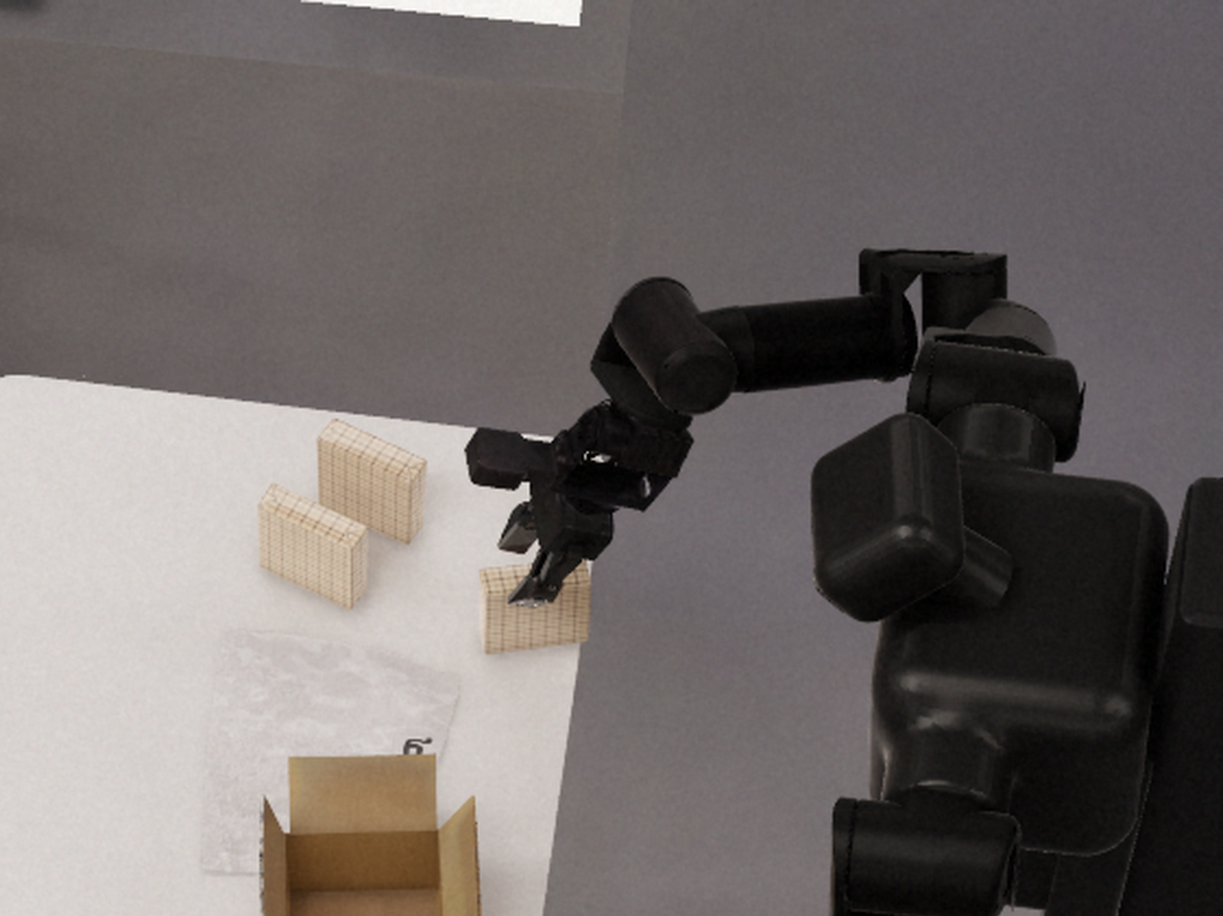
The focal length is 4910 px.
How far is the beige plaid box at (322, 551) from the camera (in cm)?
454.5
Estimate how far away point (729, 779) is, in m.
5.439
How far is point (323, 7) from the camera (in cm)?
607.1
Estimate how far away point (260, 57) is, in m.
6.019
